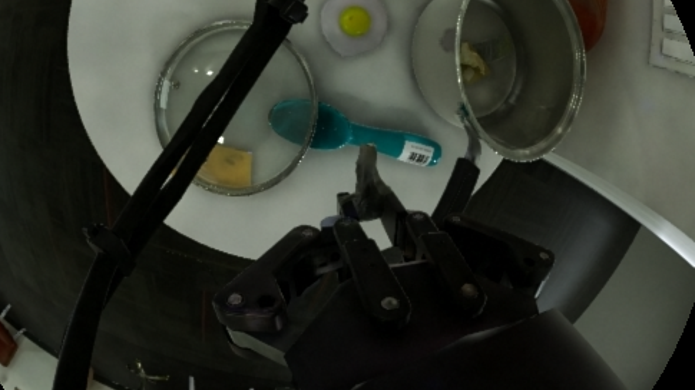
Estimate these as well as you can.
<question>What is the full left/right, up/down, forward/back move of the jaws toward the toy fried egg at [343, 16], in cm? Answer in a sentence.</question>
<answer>The three-part move needed to put the fingertips on the toy fried egg at [343, 16] is 0.2cm to the left, 14.2cm up and 10.1cm forward.</answer>
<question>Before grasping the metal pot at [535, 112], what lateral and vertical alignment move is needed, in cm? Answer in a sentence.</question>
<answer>To point right at the metal pot at [535, 112], I need to shift 21.6cm to the right and 6.5cm up.</answer>
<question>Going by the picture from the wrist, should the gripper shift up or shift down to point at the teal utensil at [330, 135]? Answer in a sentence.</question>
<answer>Aiming the end effector at the teal utensil at [330, 135] requires, in the camera image, a move up.</answer>
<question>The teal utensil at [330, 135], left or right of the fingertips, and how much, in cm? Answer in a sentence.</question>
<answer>Laterally, the teal utensil at [330, 135] lies away from the gripper tips by 1.3cm to the left.</answer>
